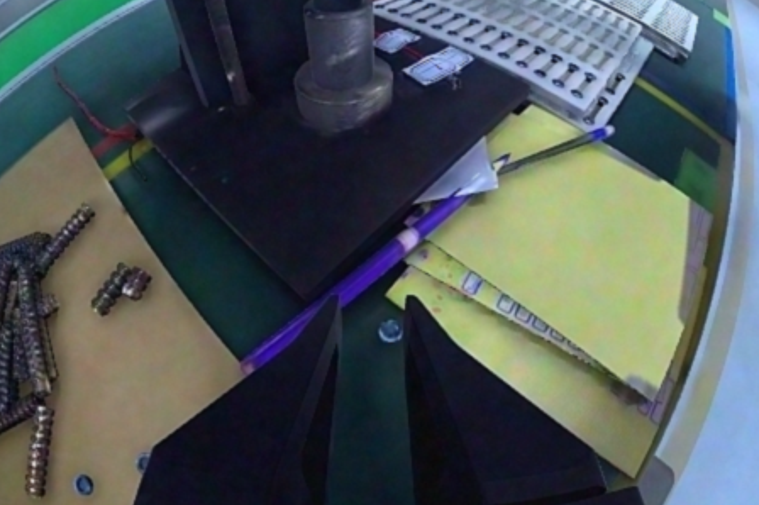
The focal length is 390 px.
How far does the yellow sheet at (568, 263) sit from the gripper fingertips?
about 111 mm

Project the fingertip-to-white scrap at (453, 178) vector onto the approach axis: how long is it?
about 98 mm

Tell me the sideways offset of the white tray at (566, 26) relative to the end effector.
184 mm right

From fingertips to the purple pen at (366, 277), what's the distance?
about 53 mm

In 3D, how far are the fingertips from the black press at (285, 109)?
about 158 mm

